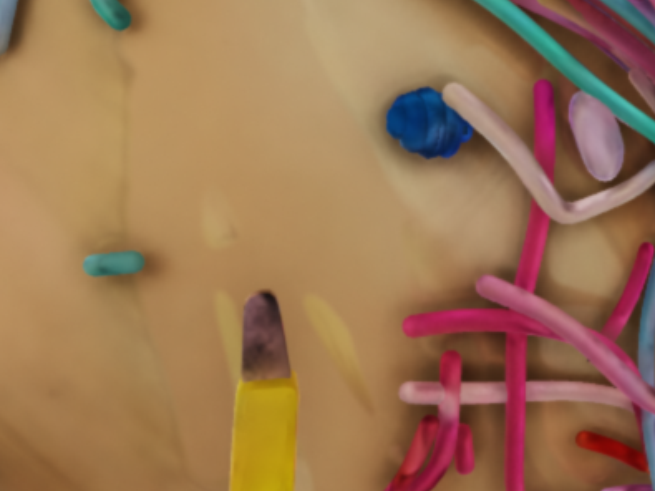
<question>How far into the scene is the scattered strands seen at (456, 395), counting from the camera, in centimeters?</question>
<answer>Around 13.3 centimeters</answer>
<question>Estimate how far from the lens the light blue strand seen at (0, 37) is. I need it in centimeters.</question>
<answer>Around 10.8 centimeters</answer>
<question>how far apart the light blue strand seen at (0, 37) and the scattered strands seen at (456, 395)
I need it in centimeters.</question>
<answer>Around 17.4 centimeters</answer>
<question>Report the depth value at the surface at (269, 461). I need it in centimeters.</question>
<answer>Around 8.2 centimeters</answer>
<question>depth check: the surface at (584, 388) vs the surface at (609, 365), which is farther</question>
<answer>The surface at (584, 388)</answer>
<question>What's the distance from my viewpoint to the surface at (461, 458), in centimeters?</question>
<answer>Around 14.2 centimeters</answer>
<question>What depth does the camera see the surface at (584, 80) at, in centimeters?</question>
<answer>Around 12.5 centimeters</answer>
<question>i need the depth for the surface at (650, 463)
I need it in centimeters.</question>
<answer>Around 13.6 centimeters</answer>
